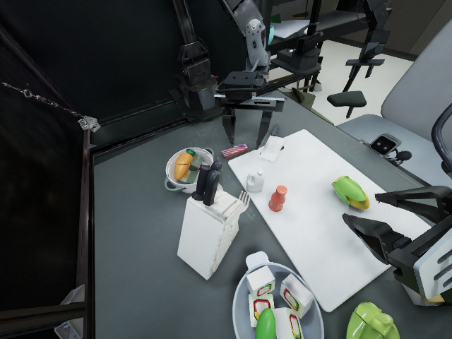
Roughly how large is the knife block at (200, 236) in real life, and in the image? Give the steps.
Actual size: about 14.5 cm
Edges: (186, 262), (225, 192)
Size in the image = sqrt((225 - 186)^2 + (262 - 192)^2) = 80 px
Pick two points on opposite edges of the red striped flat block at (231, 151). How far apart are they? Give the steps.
Actual size: about 7.6 cm
Edges: (223, 155), (246, 146)
Size in the image = sqrt((246 - 223)^2 + (155 - 146)^2) = 25 px
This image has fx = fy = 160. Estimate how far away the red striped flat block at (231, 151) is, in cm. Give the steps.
Distance = focal length * actual size / size in the image = 160 * 7.6 / 25 = 48.6 cm
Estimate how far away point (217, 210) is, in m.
0.229
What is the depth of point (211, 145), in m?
0.501
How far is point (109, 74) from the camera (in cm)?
54.3
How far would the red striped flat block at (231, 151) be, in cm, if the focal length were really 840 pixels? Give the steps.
Distance = focal length * actual size / size in the image = 840 * 7.6 / 25 = 255.4 cm
